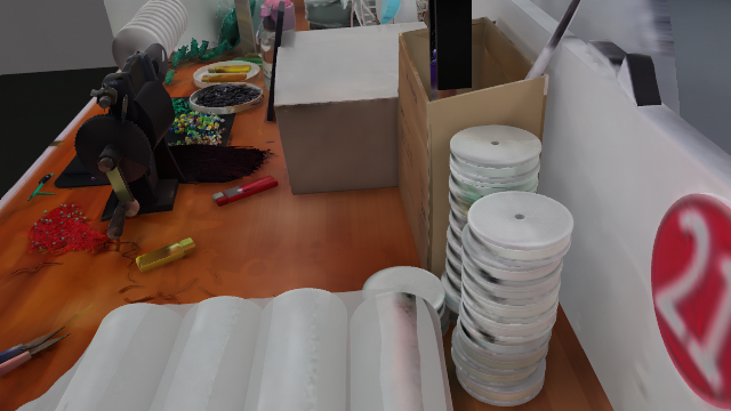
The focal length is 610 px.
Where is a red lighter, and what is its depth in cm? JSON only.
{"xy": [225, 195], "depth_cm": 70.8}
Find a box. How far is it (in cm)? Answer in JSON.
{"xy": [347, 114], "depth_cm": 66.8}
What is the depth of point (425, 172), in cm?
50.9
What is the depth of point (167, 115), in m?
0.680
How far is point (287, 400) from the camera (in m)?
0.360
